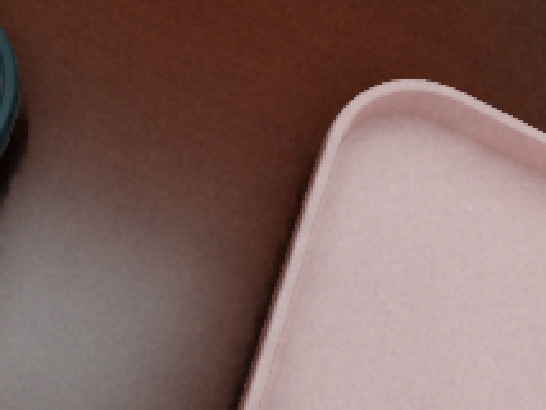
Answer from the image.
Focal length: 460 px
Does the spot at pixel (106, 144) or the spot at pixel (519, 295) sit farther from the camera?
the spot at pixel (519, 295)
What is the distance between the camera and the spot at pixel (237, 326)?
about 121 millimeters
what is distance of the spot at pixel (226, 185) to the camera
about 141 millimeters
